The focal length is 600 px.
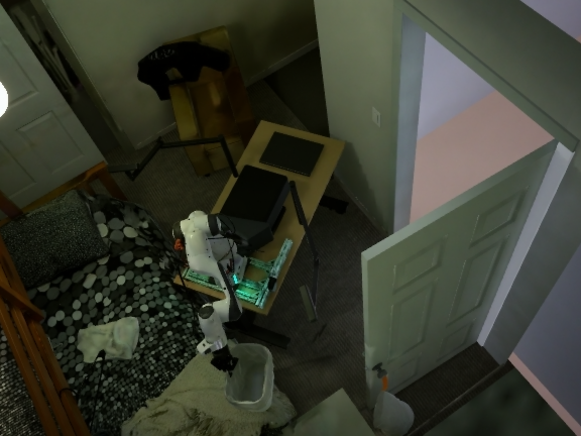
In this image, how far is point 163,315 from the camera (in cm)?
329.8

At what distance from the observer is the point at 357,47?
294.8 centimetres

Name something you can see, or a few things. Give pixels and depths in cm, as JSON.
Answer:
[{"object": "plastic bag", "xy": [389, 407], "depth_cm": 317.6}, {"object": "laptop", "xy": [282, 149], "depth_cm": 371.8}, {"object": "white room door", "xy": [439, 298], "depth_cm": 264.0}, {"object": "white cloth", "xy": [105, 335], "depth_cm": 324.0}, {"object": "dark speckled pillow", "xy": [56, 231], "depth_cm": 345.6}, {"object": "white bin", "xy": [258, 369], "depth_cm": 285.6}]

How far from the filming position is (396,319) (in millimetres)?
2564

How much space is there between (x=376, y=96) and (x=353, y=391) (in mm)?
1805

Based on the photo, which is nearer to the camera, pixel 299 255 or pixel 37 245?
pixel 37 245

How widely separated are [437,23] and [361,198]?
2048 mm

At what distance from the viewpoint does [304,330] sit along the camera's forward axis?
3.944 m

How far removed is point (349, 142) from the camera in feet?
12.464

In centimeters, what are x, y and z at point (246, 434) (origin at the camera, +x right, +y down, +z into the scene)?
(-21.0, 103.7, 288.8)

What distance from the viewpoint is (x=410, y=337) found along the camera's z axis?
2879 mm

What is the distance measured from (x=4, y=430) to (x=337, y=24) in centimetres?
229.9

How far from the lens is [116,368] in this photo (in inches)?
125.20

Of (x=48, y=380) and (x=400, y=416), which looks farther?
(x=400, y=416)

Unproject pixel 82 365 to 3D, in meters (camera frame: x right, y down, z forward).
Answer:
(-1.108, 0.786, 3.200)

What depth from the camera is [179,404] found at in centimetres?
290.9

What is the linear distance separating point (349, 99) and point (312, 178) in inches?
20.46

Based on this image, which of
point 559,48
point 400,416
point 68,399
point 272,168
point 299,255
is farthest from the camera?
point 299,255
